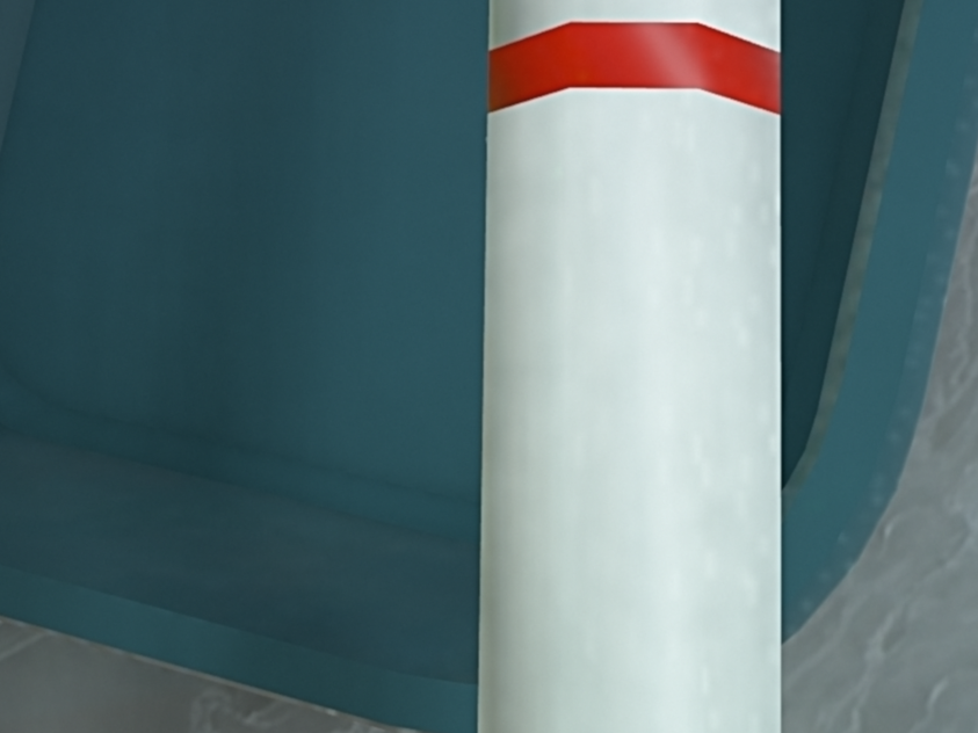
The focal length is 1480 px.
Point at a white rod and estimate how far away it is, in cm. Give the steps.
Location: (594, 87)
Edge pixels: (482, 410), (780, 410)
Span in pixels = 780 - 482 = 298 px
Real span ≈ 1.8 cm
Distance = focal length · real span / span in pixels = 1480 · 1.8 / 298 = 8.9 cm
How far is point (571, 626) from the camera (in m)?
0.08
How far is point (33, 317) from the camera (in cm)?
26.4
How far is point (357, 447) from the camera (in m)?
0.24
